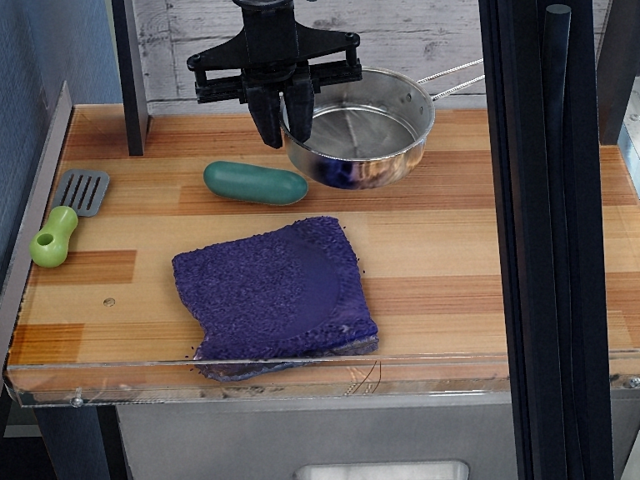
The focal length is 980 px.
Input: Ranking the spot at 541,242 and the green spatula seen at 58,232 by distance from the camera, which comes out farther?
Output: I'd go with the green spatula seen at 58,232.
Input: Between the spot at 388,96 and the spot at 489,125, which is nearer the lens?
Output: Looks like the spot at 489,125.
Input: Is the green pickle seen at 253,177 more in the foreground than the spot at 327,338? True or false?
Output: false
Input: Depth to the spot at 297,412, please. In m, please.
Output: The spot at 297,412 sits about 0.601 m away.
